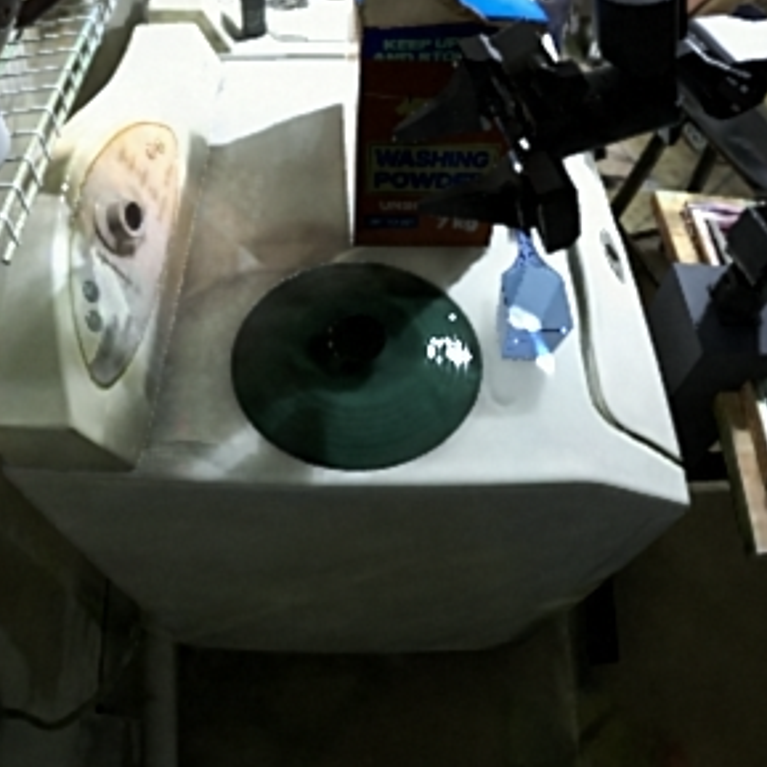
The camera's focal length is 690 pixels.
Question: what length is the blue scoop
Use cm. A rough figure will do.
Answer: Around 11 cm

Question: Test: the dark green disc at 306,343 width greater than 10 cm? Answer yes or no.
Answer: Yes

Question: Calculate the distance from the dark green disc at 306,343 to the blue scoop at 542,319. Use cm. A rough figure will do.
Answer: Around 25 cm

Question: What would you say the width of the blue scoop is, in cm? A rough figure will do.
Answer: Around 7 cm

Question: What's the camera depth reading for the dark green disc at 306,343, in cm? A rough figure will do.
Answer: Around 66 cm

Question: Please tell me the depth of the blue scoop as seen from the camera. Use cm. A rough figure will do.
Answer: Around 69 cm

